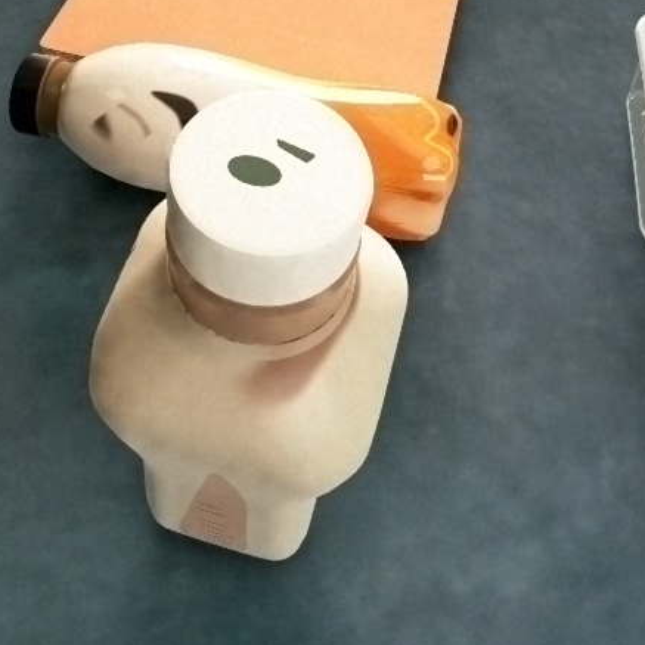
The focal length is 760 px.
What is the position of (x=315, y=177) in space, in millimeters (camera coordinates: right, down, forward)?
(-1, -21, 109)

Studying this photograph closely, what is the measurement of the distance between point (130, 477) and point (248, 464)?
169mm

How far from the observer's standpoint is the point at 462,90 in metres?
0.403

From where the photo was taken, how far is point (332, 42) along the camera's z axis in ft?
1.270

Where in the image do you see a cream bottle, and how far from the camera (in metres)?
(315, 366), 0.136 metres

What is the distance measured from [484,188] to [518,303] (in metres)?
0.065

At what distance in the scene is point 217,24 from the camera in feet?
1.256

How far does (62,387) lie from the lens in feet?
1.012

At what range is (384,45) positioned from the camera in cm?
39.1

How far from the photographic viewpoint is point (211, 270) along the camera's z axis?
0.110 meters

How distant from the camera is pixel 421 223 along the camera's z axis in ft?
1.059

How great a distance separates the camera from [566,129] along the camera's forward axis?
40.2cm

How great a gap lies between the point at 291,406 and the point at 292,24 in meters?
0.307

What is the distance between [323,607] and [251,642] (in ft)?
0.104

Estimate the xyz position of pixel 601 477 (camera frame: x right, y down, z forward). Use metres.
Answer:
(0.123, 0.070, 0.321)
